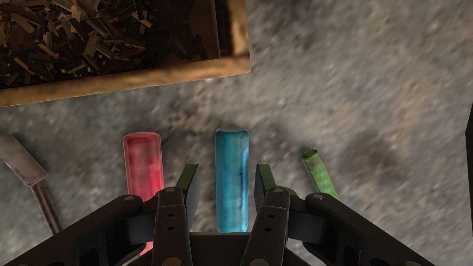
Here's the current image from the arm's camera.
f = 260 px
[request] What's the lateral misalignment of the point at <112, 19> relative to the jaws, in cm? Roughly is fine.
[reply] Left 7 cm
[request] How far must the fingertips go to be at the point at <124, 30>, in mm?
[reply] 116 mm
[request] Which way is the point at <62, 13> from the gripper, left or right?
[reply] Left
